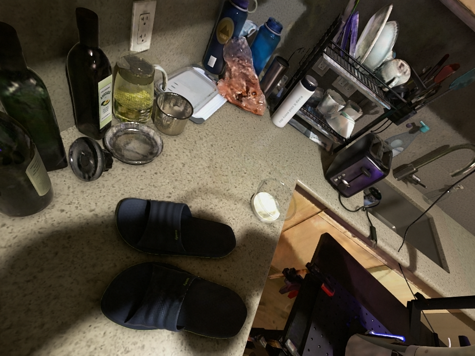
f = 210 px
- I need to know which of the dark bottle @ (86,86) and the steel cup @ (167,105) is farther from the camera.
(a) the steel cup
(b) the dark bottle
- a
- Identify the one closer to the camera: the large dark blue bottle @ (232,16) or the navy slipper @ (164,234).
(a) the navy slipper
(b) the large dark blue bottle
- a
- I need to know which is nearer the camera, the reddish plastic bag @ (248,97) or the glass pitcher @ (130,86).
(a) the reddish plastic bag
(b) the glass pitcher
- b
